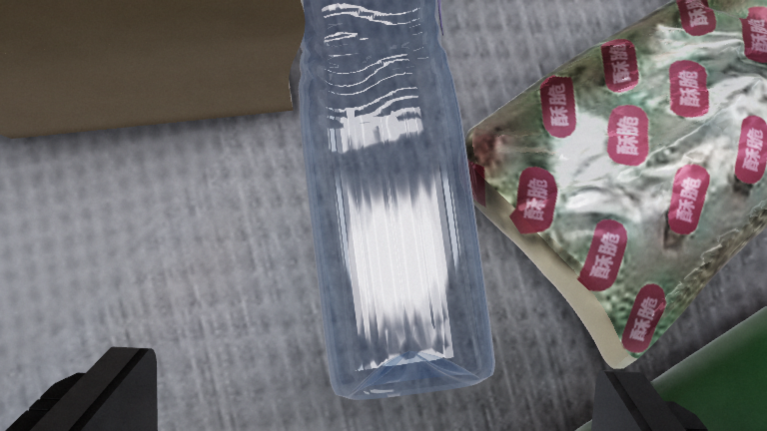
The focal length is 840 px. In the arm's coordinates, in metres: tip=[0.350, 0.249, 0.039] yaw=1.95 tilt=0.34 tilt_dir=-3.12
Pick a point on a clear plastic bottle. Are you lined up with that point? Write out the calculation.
Clear plastic bottle: pixel (371, 224)
Going straight down, the gripper lands at: (336, 362)
Offset right in the image ≈ 0.008 m
Offset up in the image ≈ 0.043 m
Image right, in the arm's axes = (cos(yaw), sin(yaw)) = (cos(1.95), sin(1.95)) = (-0.370, 0.929)
Image up, in the arm's axes = (-sin(yaw), cos(yaw)) = (-0.929, -0.370)
Move = offset right × image right + offset up × image up = 0.008 × (-0.370, 0.929) + 0.043 × (-0.929, -0.370) = (-0.043, -0.008) m
Target = tip + move = (0.350, 0.249) + (-0.043, -0.008) = (0.307, 0.241) m
Distance to move = √((-0.043)² + (-0.008)²) = 0.044 m
Lined up (within 0.02 m)? 0.044 ≥ 0.02, so no
